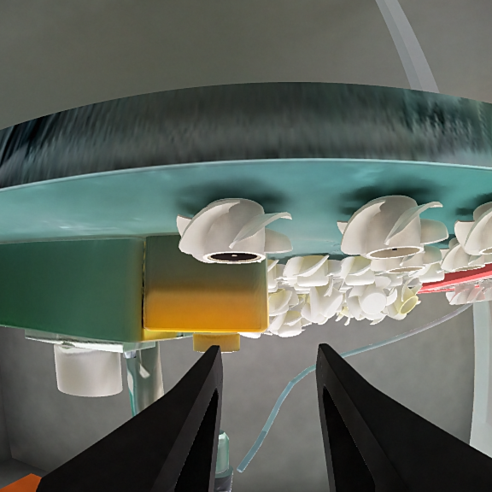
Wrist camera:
Centering the claw on the pneumatic press hose at pixel (252, 452) means moving it 1.4 cm to the left and 29.5 cm down.
Measured at the fingertips, my distance to the heaped impeller at pixel (372, 301) is 17.7 cm.
Ignoring sideways offset, the pneumatic press hose at pixel (252, 452) is ahead of the fingertips along the gripper's axis by 11.8 cm.
The planar move that aligns the end effector with the white impeller at pixel (217, 229) is 1.9 cm to the left and 3.8 cm up.
The range from the camera to the white impeller at pixel (217, 229) is 11.4 cm.
